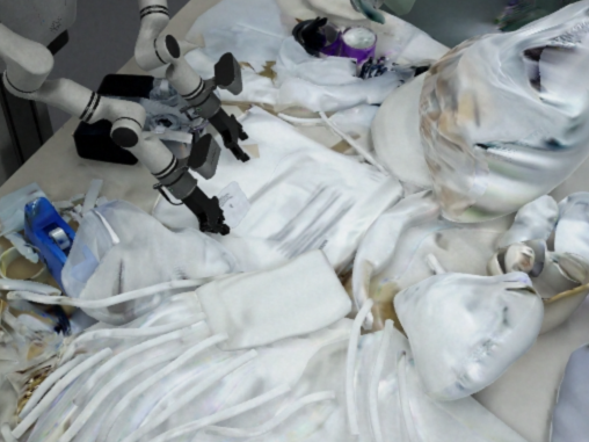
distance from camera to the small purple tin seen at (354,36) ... 7.7 feet.
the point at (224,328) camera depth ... 5.8 feet.
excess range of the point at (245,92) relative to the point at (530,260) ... 1.4 feet.
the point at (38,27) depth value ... 6.3 feet.
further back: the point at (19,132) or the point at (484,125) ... The point at (19,132).
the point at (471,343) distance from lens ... 5.3 feet.
